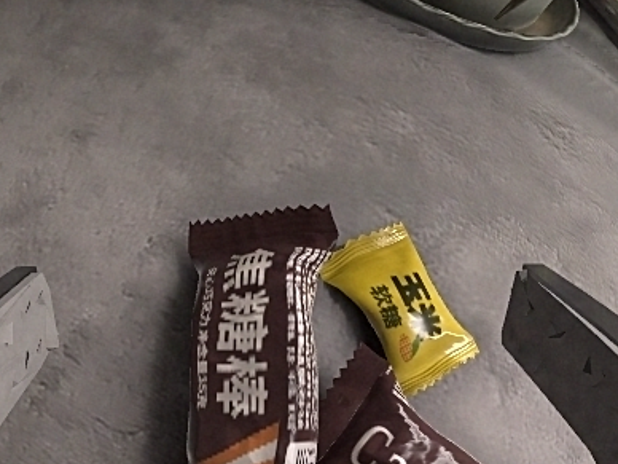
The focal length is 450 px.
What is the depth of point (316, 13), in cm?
16.8
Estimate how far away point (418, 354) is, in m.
0.118
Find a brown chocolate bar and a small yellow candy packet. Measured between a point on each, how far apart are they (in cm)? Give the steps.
Brown chocolate bar: at (255, 377), depth ≈ 9.5 cm
Small yellow candy packet: at (397, 310), depth ≈ 12.0 cm
Offset in the image plane ≈ 3.9 cm
Depth offset = 12.0 − 9.5 = 2.5 cm
Distance = √(offset in the image plane² + depth offset²) = √(3.9² + 2.5²) = 4.6 cm
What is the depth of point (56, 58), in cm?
14.9
